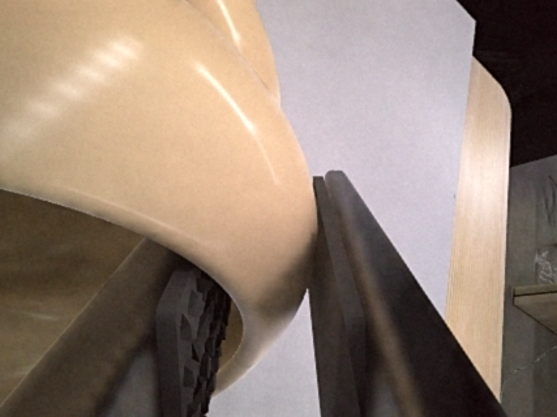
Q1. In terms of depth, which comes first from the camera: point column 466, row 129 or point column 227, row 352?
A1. point column 227, row 352

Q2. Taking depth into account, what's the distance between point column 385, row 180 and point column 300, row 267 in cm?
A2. 23.4 centimetres

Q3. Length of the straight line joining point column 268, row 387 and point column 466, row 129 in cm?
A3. 31.2 centimetres

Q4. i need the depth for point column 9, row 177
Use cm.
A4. 3.4 centimetres

